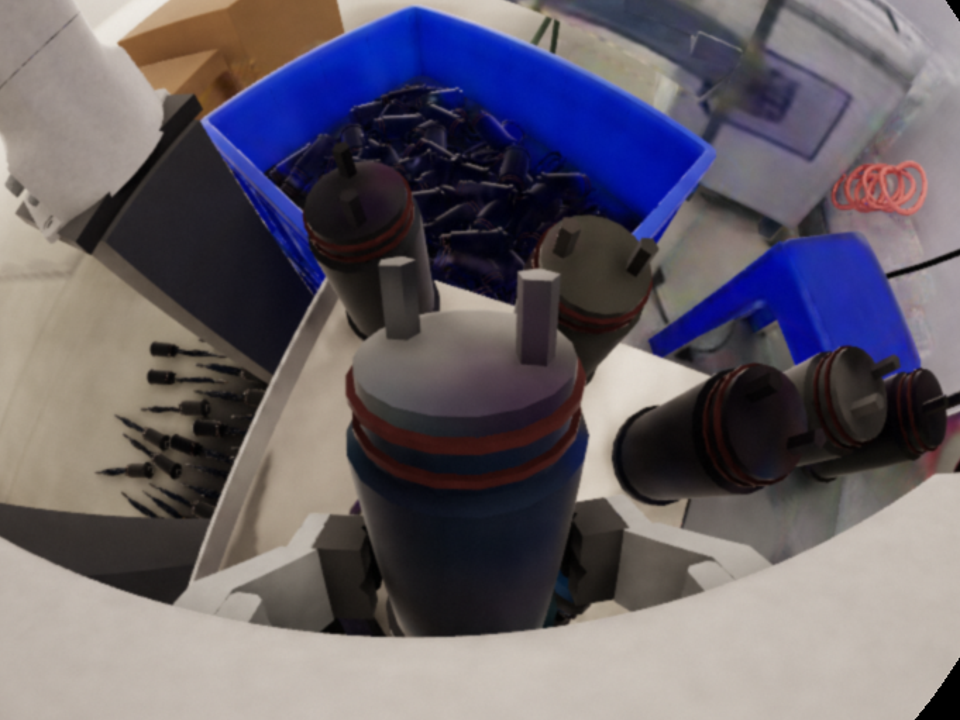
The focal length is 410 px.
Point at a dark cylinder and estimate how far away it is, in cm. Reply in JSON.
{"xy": [467, 402], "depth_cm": 4.9}
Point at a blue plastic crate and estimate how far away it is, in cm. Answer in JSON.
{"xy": [653, 188], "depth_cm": 52.9}
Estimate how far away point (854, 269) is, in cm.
45.4
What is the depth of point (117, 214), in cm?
25.3
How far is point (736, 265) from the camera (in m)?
1.010
